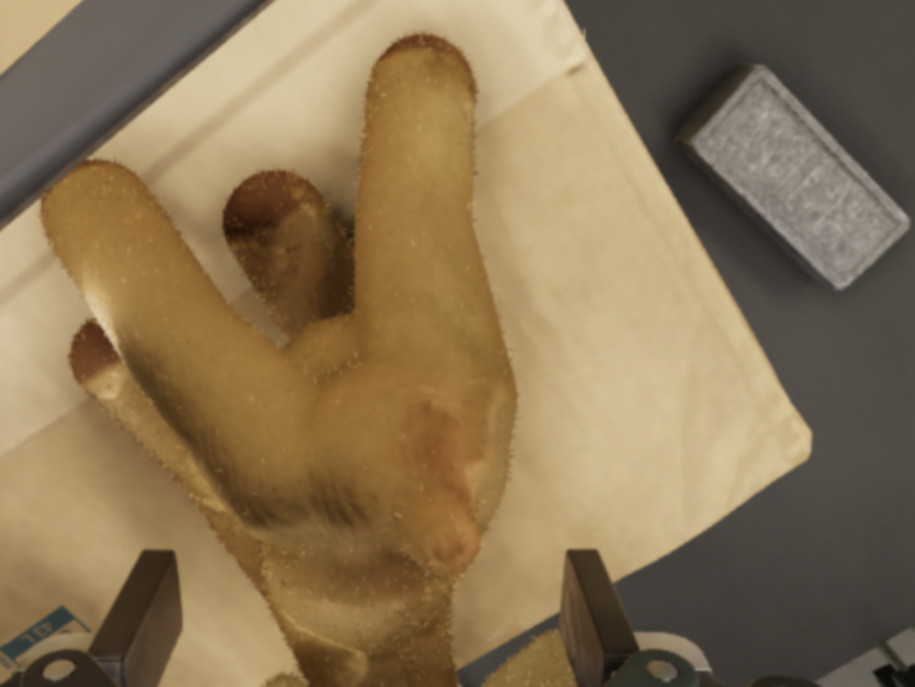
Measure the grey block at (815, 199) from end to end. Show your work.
Actual size ≈ 13.0 cm
Opposite edges: (711, 94), (876, 260)
Size in pixels = √((876 - 711)² + (260 - 94)²) = 234 px
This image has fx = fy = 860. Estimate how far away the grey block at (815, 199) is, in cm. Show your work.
Distance = focal length × actual size / size in pixels = 860 × 13.0 / 234 = 47.8 cm
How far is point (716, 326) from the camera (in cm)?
23.7
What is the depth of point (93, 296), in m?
0.184
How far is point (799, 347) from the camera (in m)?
0.520
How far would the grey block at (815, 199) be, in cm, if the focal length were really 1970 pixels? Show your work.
Distance = focal length × actual size / size in pixels = 1970 × 13.0 / 234 = 109.4 cm
